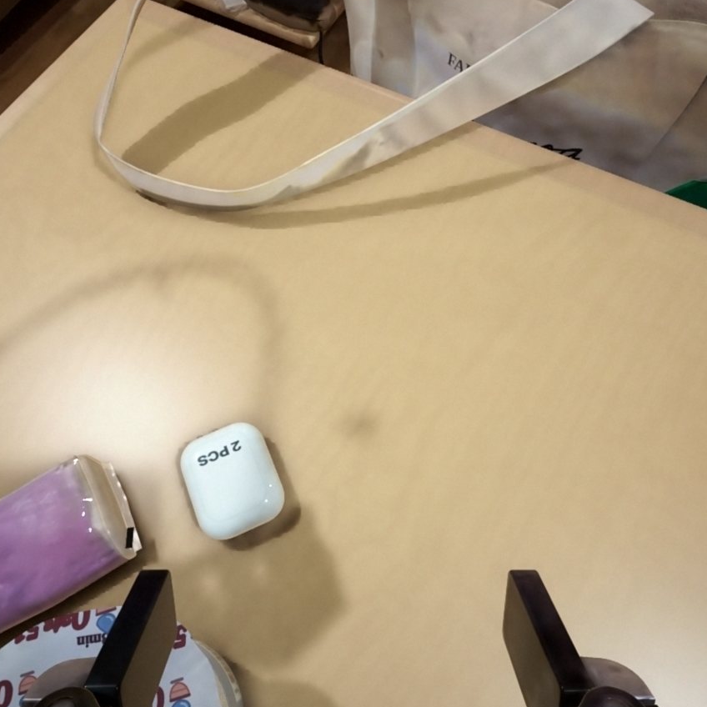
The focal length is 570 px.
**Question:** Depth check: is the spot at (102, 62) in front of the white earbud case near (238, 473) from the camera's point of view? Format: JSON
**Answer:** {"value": false}

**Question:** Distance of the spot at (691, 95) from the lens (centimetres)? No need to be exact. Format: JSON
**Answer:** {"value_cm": 36}

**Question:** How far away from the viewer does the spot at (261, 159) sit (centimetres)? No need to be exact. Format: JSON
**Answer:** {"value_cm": 38}

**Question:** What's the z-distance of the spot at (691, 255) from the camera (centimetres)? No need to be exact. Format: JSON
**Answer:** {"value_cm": 34}

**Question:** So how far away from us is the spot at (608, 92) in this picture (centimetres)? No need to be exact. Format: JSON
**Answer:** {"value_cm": 38}

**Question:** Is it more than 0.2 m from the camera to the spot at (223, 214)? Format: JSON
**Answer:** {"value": true}

